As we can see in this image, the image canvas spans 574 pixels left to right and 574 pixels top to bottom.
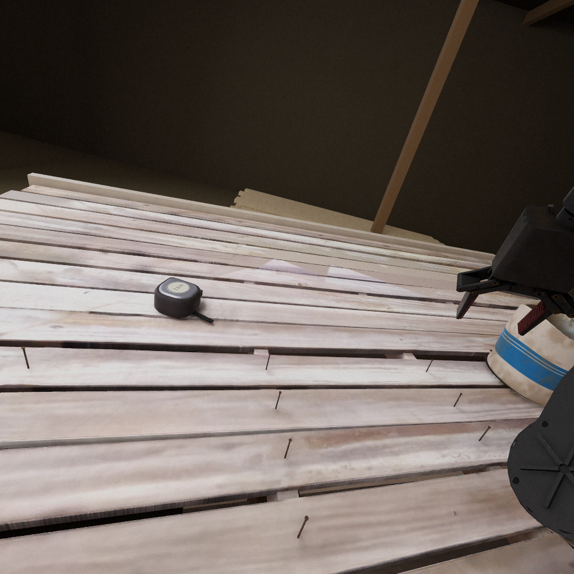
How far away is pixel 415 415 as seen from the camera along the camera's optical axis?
480mm

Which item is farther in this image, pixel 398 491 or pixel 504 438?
pixel 504 438

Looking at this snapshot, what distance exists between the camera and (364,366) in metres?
0.56

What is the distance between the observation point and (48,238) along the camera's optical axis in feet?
2.23

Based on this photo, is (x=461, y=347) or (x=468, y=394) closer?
(x=468, y=394)

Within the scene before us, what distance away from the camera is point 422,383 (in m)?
0.56

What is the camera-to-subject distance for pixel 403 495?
363 millimetres

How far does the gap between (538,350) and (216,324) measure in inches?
24.34

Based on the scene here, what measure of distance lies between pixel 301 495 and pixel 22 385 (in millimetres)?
410

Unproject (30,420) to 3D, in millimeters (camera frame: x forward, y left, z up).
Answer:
(335, 296, -154)

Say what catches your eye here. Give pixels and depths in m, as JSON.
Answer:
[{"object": "wooden plank", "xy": [288, 314], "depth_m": 0.644}]

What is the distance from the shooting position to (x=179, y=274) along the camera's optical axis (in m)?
0.69

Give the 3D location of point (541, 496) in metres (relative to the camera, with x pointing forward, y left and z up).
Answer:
(0.167, -0.146, -0.120)

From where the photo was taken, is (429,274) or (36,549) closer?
(36,549)

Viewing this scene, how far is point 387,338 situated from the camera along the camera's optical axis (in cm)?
65.7

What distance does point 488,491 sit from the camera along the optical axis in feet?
1.29

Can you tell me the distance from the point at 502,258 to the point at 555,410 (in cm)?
26.0

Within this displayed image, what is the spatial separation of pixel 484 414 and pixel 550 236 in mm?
346
